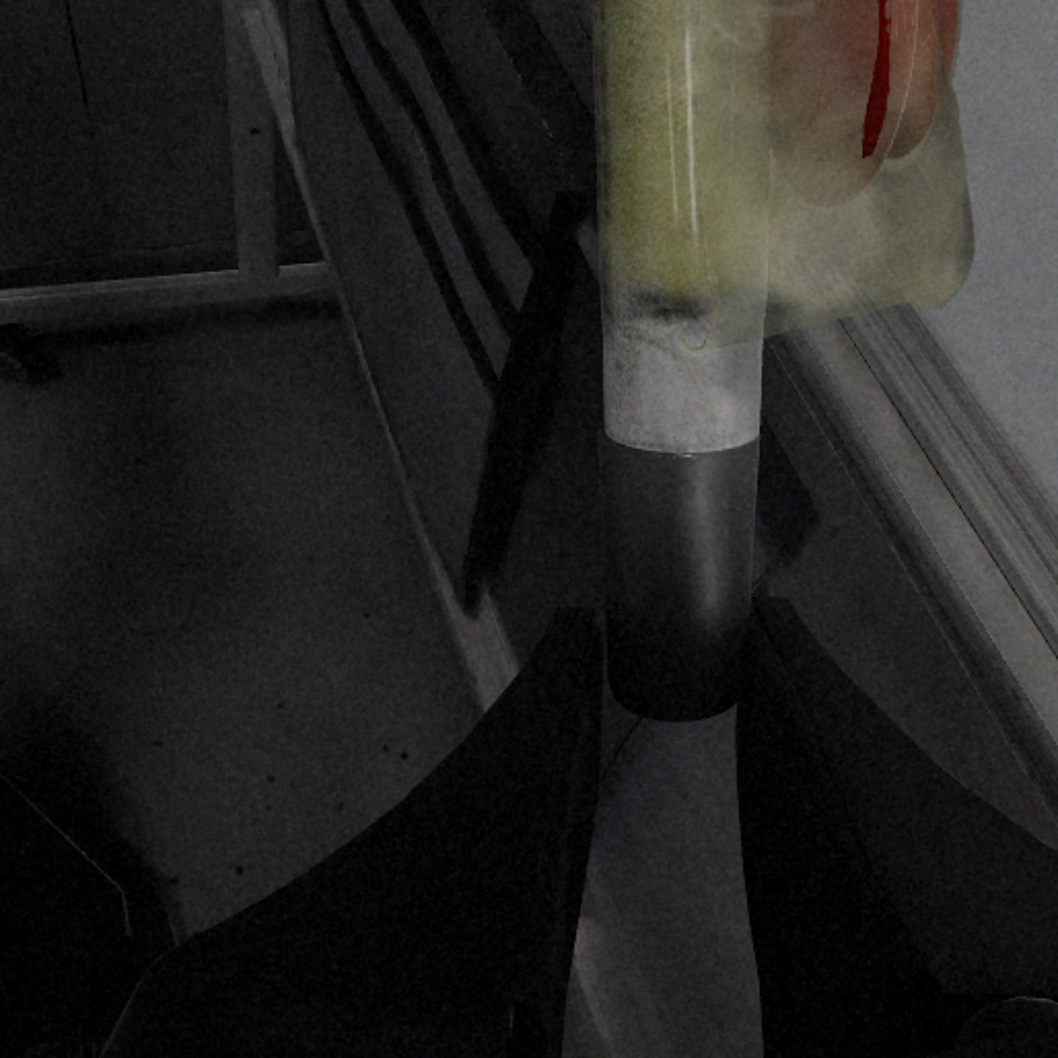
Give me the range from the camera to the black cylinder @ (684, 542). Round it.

About 4 in

